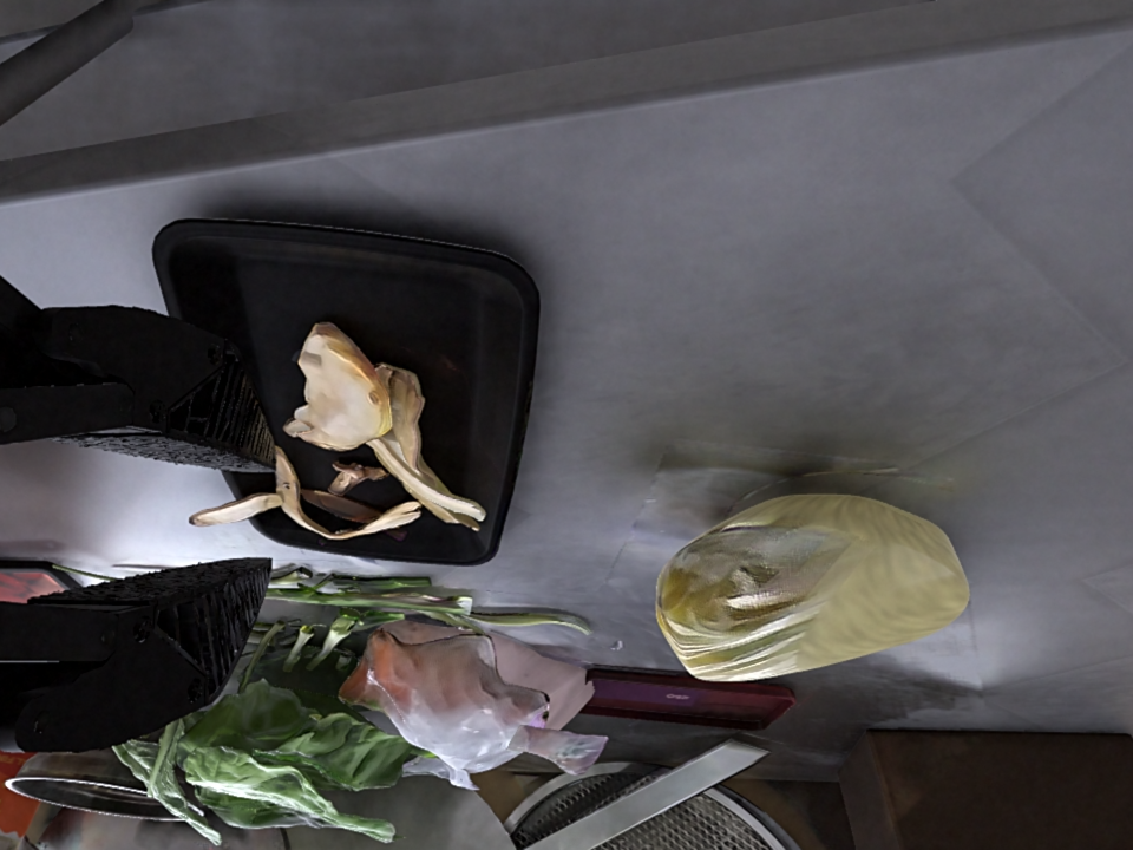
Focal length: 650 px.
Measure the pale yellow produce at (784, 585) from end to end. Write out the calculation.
Physical span: about 15.6 cm
Opposite edges: (657, 617), (951, 544)
Apparent span = sqrt((951 - 657)^2 + (617 - 544)^2) = 303 px
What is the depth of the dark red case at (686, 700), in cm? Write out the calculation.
Physical span: about 15.6 cm
Opposite edges: (595, 691), (787, 711)
Apparent span = sqrt((787 - 595)^2 + (711 - 691)^2) = 193 px
Depth = focal length * physical span / apparent span = 650 * 15.6 / 193 = 52.5 cm
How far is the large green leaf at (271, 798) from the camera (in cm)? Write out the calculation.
Physical span: about 16.5 cm
Opposite edges: (186, 771), (396, 839)
Apparent span = sqrt((396 - 186)^2 + (839 - 771)^2) = 221 px
Depth = focal length * physical span / apparent span = 650 * 16.5 / 221 = 48.5 cm
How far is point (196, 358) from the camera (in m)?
0.140
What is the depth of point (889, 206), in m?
0.215
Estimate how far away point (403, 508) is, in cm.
35.2
